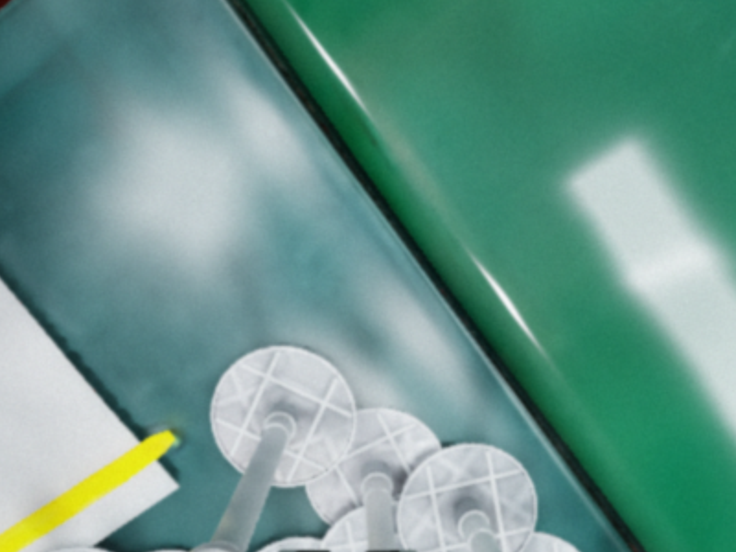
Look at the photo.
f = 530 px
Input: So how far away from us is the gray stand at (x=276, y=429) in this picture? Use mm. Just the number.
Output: 328
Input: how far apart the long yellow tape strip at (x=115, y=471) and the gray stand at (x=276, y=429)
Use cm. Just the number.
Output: 12.3
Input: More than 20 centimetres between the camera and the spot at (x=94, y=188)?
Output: Yes
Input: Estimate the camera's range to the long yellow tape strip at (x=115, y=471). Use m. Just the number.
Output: 0.362
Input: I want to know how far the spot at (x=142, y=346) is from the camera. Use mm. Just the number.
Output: 351
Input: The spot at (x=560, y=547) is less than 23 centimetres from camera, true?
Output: No
